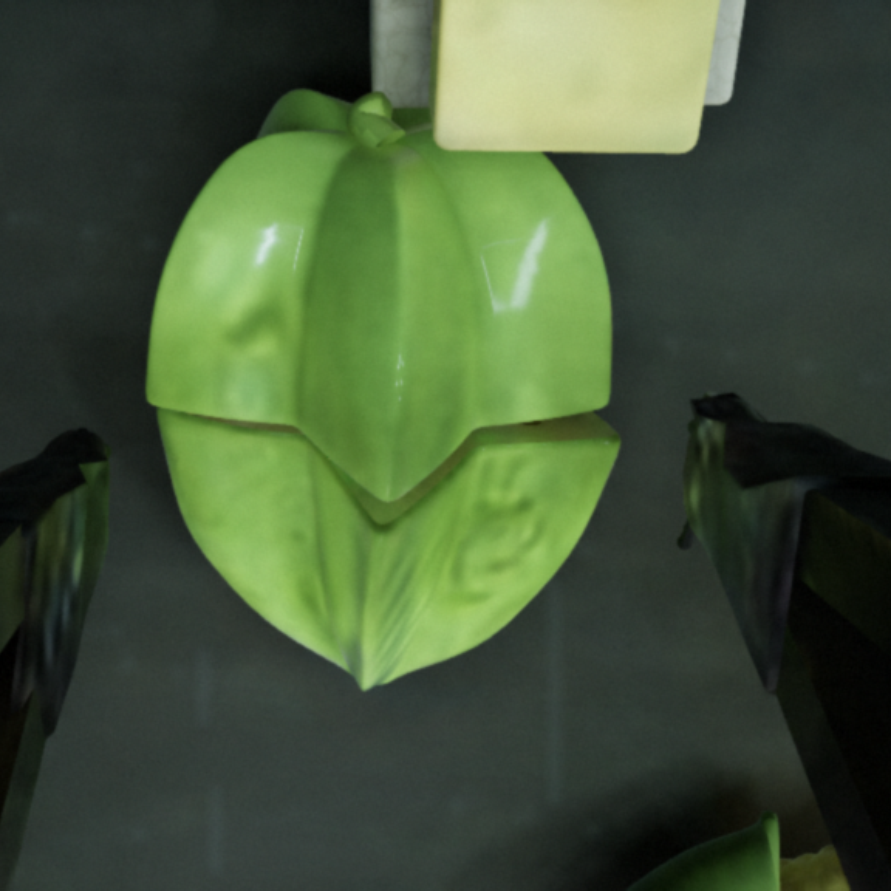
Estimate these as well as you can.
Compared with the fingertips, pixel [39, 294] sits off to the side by 4.4 centimetres to the left.
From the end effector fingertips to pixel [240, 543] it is 2.7 centimetres.
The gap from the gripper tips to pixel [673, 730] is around 9.3 centimetres.
